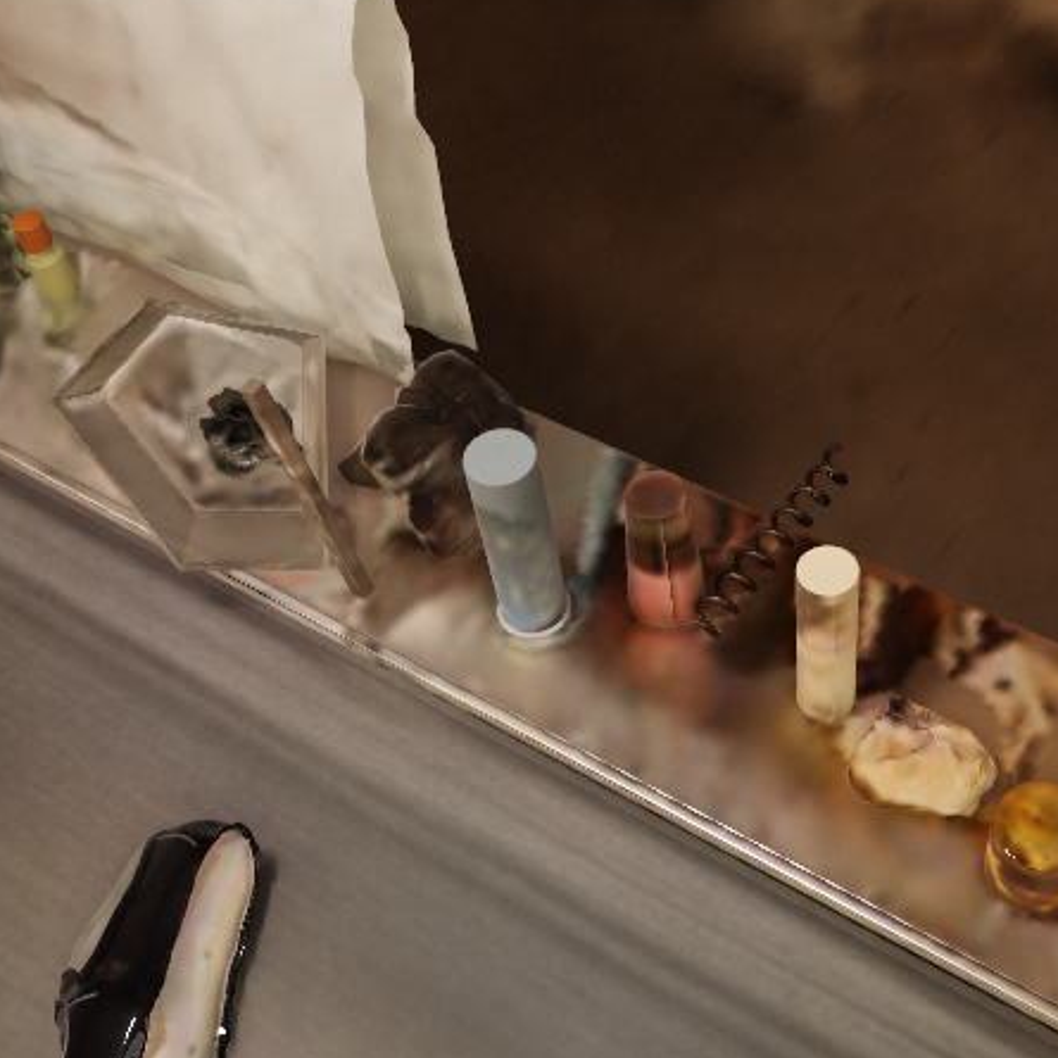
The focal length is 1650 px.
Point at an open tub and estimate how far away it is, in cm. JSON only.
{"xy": [191, 507], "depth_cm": 132.8}
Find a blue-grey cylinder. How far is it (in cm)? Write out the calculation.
Location: (526, 564)
Edges: (483, 542), (551, 526)
Apparent size = sqrt((551 - 483)^2 + (542 - 526)^2) = 70 px
Actual size ≈ 4.9 cm
Distance = focal length * actual size / apparent size = 1650 * 4.9 / 70 = 115.5 cm
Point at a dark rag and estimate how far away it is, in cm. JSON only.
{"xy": [424, 422], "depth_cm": 125.5}
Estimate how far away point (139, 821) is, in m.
1.174
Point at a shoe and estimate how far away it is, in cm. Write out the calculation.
Location: (191, 897)
Edges: (55, 1010), (227, 1043)
Apparent size = sqrt((227 - 55)^2 + (1043 - 1010)^2) = 175 px
Actual size ≈ 11.0 cm
Distance = focal length * actual size / apparent size = 1650 * 11.0 / 175 = 103.7 cm
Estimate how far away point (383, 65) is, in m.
1.188
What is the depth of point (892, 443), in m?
2.234
